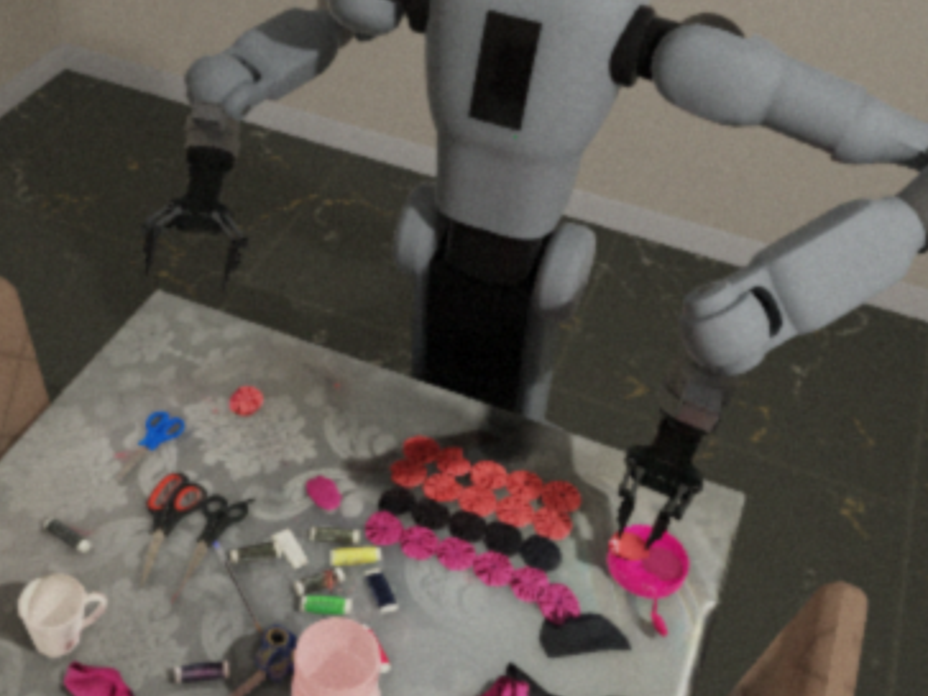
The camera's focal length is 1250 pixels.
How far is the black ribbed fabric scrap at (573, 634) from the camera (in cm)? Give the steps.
Physical span ≈ 9.8 cm
Opposite edges: (539, 639), (620, 629)
Span in pixels = sqrt((620 - 539)^2 + (639 - 629)^2) = 82 px
Distance = focal length * physical span / span in pixels = 1250 * 9.8 / 82 = 149.4 cm
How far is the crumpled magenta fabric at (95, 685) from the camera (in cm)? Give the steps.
Physical span ≈ 6.5 cm
Opposite edges: (66, 685), (127, 685)
Span in pixels = 127 - 66 = 61 px
Distance = focal length * physical span / span in pixels = 1250 * 6.5 / 61 = 133.2 cm
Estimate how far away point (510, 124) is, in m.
1.580
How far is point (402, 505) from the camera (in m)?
1.600
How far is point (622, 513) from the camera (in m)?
1.486
